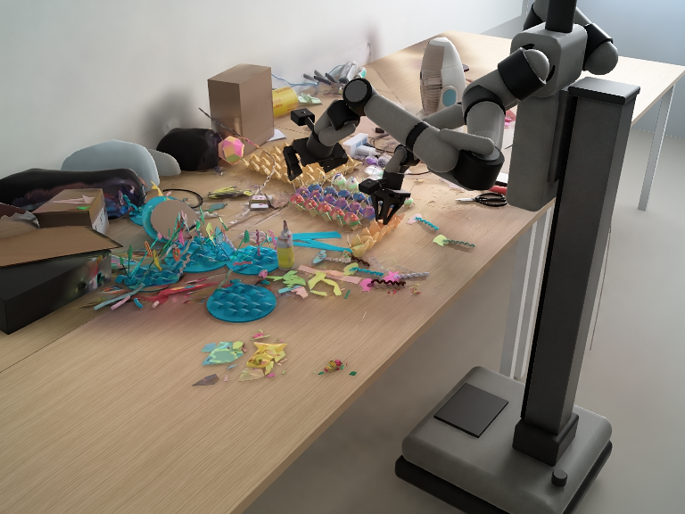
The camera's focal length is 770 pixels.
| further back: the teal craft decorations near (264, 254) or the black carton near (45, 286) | teal craft decorations |
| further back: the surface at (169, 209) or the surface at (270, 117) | surface at (270, 117) |
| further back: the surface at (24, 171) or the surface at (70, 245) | surface at (24, 171) |
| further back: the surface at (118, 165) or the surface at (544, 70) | surface at (118, 165) |
